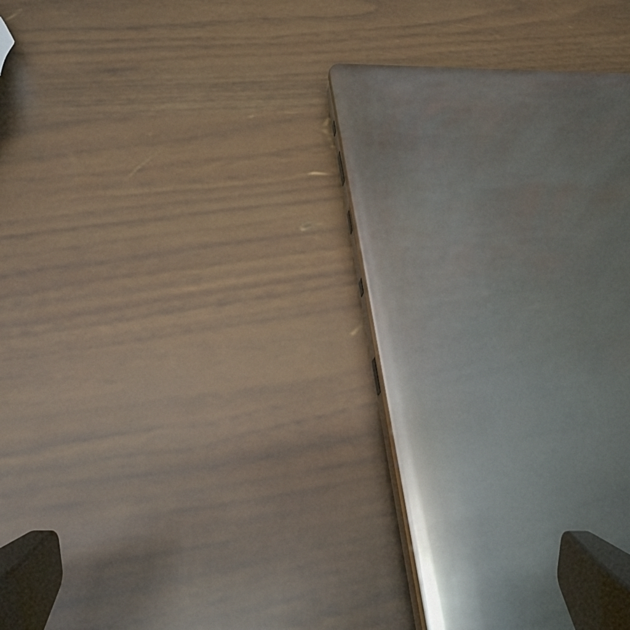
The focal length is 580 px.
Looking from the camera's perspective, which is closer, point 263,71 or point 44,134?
point 44,134

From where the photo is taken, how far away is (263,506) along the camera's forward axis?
16.8 centimetres

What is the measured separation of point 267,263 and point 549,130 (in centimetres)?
12.1

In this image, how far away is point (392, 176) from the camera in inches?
8.03

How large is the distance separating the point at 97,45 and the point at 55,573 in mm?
205

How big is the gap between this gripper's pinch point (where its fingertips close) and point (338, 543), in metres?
0.069

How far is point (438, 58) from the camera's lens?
0.846 feet

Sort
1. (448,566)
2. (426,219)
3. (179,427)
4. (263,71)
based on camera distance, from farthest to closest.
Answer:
1. (263,71)
2. (426,219)
3. (179,427)
4. (448,566)

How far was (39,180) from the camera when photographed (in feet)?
0.661

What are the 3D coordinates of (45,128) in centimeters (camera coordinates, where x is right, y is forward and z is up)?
(-9.7, 21.1, 6.7)

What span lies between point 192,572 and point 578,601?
0.102m

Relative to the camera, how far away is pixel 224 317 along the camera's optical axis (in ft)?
0.625

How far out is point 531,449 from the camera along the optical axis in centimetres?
16.9

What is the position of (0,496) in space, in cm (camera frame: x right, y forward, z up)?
(-8.6, 15.9, -4.9)

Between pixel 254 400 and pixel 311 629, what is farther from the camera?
pixel 254 400

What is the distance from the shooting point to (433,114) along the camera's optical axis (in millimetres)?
219

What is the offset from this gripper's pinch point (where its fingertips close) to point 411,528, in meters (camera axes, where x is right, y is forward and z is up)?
(0.027, 0.054, -0.015)

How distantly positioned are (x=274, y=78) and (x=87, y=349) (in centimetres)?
13.3

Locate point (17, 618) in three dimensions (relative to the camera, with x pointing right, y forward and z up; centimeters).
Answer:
(-4.4, 8.7, -4.5)

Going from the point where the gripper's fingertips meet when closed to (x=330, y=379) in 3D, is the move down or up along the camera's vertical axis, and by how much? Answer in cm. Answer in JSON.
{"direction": "up", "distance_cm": 2.2}

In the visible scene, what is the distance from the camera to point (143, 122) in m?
0.219

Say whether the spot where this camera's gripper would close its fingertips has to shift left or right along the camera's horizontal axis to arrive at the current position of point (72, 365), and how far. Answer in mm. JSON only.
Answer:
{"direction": "left", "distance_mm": 73}

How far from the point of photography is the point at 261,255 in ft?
0.664

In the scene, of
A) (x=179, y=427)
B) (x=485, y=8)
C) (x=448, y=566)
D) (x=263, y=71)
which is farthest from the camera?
(x=485, y=8)

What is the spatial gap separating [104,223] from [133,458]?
0.266ft

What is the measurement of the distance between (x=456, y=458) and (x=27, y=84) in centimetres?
20.1

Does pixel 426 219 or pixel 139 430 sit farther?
pixel 426 219
